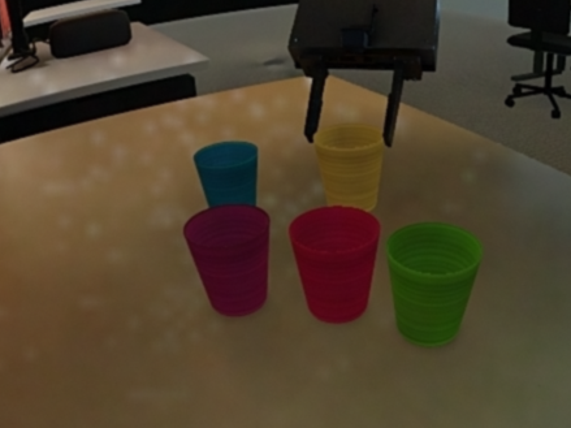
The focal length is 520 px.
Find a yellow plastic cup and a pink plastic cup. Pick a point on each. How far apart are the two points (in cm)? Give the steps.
Yellow plastic cup: pixel (351, 173), depth ≈ 51.8 cm
Pink plastic cup: pixel (336, 285), depth ≈ 41.0 cm
Difference in the image plane ≈ 9.7 cm
Depth difference = 51.8 − 41.0 = 10.8 cm
Distance = √(difference in the image plane² + depth difference²) = √(9.7² + 10.8²) = 14.5 cm
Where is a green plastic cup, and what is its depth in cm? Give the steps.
Position in the image: (432, 259)
Edge pixels: (434, 222), (434, 346)
Size in the image = 346 − 222 = 124 px
Real size ≈ 10.2 cm
Distance = focal length × real size / size in the image = 520 × 10.2 / 124 = 42.8 cm
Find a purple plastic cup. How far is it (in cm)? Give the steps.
Position in the image: (226, 241)
Edge pixels: (226, 204), (226, 315)
Size in the image = 315 − 204 = 111 px
Real size ≈ 10.2 cm
Distance = focal length × real size / size in the image = 520 × 10.2 / 111 = 47.8 cm
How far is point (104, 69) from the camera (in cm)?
145.6
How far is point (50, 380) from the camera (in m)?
0.377
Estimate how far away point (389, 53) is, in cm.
53.6
